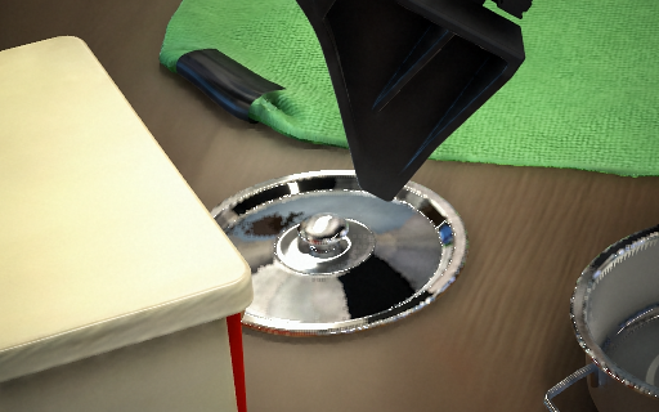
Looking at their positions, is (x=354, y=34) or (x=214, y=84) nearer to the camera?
(x=354, y=34)

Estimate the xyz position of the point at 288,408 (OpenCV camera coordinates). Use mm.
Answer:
(-13, 63, 665)

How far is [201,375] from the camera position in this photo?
55.2cm

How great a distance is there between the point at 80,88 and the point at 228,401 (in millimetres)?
115

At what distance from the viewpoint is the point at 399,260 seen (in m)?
0.722

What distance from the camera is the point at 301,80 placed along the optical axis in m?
0.829

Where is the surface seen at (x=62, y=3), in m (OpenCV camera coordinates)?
(-0.113, -0.086, 0.903)

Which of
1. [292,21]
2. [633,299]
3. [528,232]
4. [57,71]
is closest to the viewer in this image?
[57,71]

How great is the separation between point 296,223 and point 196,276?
0.206m

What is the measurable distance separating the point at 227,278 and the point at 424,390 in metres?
0.148

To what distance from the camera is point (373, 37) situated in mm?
663

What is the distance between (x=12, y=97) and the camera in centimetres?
62.0

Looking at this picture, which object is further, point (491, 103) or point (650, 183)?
point (491, 103)

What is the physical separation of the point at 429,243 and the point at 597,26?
0.524 feet

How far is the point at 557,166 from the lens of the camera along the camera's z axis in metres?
0.767

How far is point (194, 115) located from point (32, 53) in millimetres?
181

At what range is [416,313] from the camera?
0.701 meters

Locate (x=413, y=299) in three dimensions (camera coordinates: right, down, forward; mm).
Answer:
(28, 31, 700)

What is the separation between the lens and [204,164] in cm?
78.8

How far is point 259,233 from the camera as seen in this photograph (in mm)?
742

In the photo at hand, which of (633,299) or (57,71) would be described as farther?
(633,299)

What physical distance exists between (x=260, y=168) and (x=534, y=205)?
0.104 m

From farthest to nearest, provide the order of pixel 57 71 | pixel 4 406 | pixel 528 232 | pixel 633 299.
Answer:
pixel 528 232, pixel 633 299, pixel 57 71, pixel 4 406
